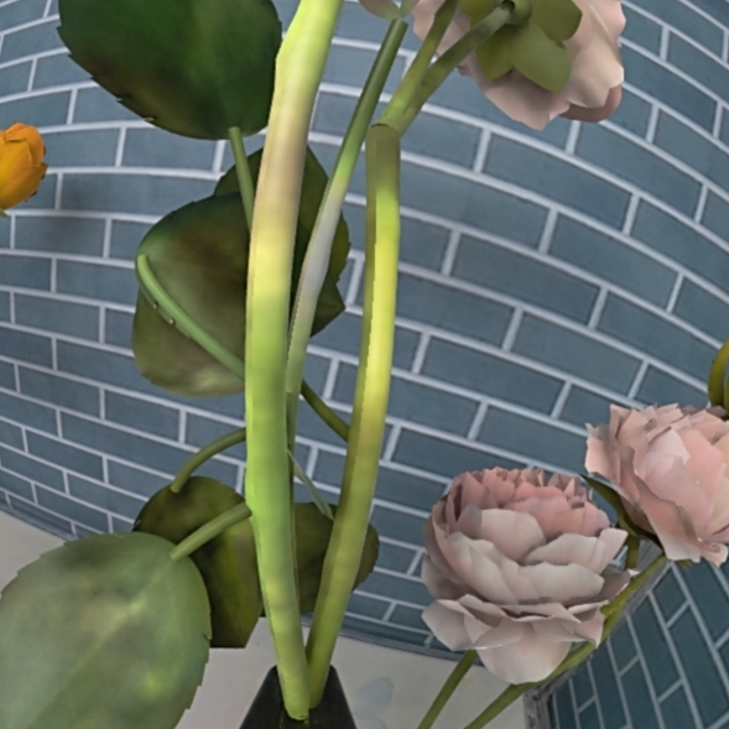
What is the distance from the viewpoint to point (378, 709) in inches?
13.39

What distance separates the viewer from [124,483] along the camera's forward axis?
413 mm

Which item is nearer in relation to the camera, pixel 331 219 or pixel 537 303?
pixel 331 219

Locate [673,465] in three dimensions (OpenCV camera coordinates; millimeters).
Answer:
(88, 23, 103)

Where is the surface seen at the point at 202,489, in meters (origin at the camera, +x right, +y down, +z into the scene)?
(-0.026, 0.020, 0.067)

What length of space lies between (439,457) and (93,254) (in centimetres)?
35.5

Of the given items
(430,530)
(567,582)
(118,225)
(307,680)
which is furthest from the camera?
(118,225)

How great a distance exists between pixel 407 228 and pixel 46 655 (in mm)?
321

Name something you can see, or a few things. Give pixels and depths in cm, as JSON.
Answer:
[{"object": "pale pink flower", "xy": [494, 558], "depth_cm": 11.0}, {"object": "yellow-orange rose", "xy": [5, 163], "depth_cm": 21.4}]

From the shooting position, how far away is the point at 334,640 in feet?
0.207

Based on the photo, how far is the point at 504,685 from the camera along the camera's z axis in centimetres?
40.1

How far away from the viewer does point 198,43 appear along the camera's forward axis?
4.9 cm

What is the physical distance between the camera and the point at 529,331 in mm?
335

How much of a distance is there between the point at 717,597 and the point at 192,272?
17.56 inches

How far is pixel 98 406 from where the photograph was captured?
38.6 cm

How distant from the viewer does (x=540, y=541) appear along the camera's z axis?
109 millimetres

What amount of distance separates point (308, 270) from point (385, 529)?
383 mm

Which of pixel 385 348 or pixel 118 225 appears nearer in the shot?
pixel 385 348
